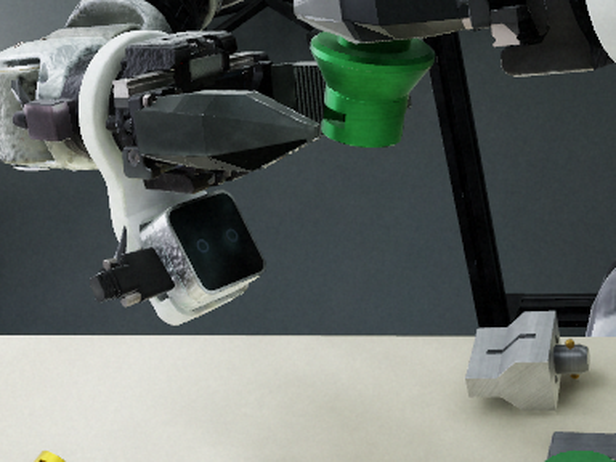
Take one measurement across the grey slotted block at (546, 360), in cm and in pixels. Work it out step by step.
True size ≈ 5.9 cm
Edges: (470, 360), (589, 360)
Apparent size = 589 − 470 = 119 px
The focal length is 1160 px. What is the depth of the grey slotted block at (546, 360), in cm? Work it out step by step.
Distance = focal length × true size / apparent size = 1160 × 5.9 / 119 = 57.5 cm
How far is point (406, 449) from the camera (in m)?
0.584
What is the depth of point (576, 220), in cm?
224.4
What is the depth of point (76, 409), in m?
0.701
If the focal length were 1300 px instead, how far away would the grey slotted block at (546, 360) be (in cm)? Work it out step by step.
Distance = focal length × true size / apparent size = 1300 × 5.9 / 119 = 64.5 cm
